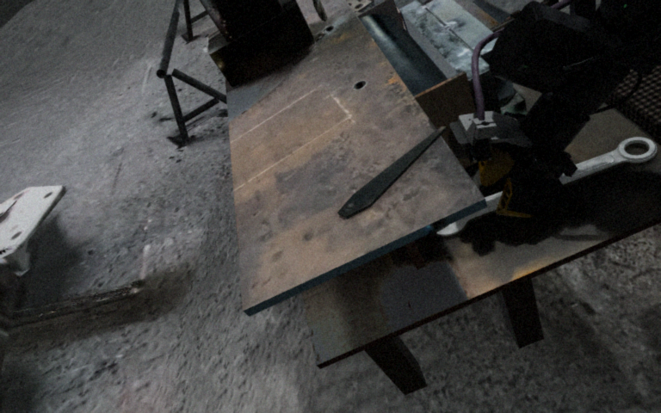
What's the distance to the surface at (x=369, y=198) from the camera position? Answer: 44.7cm
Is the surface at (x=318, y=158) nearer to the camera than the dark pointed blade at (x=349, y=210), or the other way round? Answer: The dark pointed blade at (x=349, y=210)
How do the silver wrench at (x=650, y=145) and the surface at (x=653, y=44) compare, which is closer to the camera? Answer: The surface at (x=653, y=44)
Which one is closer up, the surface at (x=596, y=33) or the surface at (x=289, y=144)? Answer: The surface at (x=596, y=33)
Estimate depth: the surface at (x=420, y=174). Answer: 44.5cm
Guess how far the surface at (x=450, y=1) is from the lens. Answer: 71.8cm
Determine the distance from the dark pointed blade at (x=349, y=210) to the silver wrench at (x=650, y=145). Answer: 38.1cm
